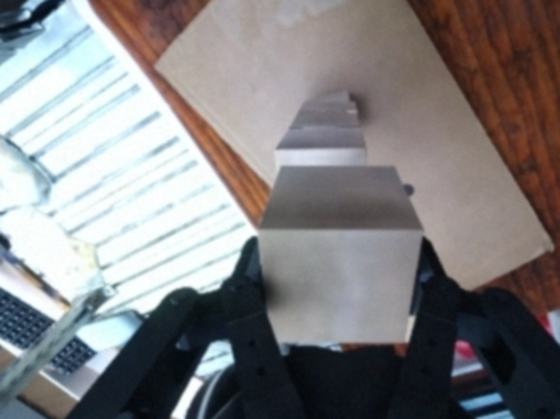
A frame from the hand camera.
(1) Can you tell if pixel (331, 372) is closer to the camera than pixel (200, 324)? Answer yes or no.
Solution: Yes
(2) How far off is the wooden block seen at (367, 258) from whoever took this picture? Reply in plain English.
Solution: Maybe 112 mm.
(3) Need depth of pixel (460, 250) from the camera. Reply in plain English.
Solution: Approximately 468 mm.
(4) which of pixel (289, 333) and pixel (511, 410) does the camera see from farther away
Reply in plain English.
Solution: Pixel (289, 333) is deeper.
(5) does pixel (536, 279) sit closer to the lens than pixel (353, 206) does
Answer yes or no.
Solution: No
